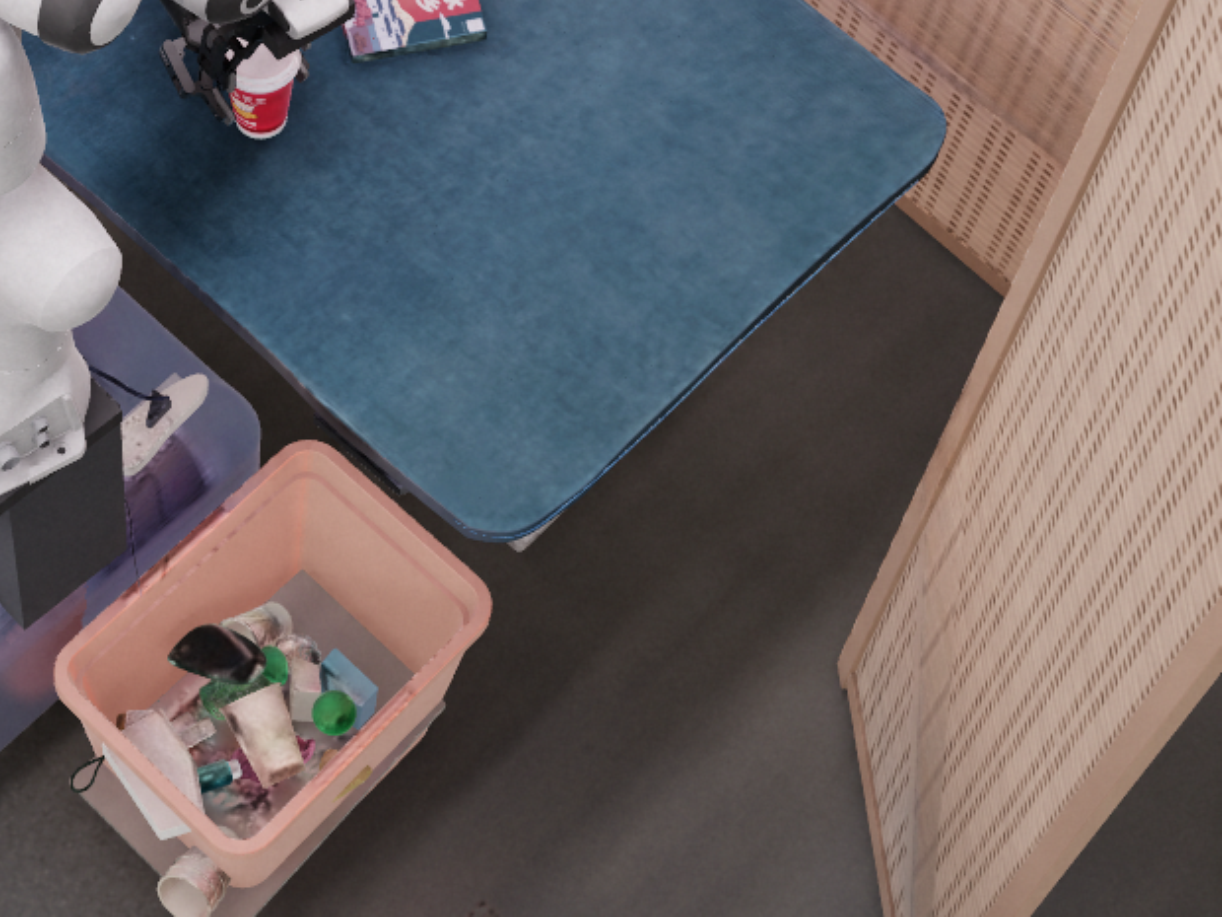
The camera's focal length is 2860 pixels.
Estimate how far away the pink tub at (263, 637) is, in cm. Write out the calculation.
Physical span: about 48.1 cm
Opposite edges: (114, 830), (408, 514)
Apparent span = sqrt((408 - 114)^2 + (830 - 514)^2) = 432 px
Depth = focal length * physical span / apparent span = 2860 * 48.1 / 432 = 318.4 cm
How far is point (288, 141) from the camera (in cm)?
296.1
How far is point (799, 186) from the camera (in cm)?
298.1
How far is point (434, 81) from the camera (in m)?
3.02
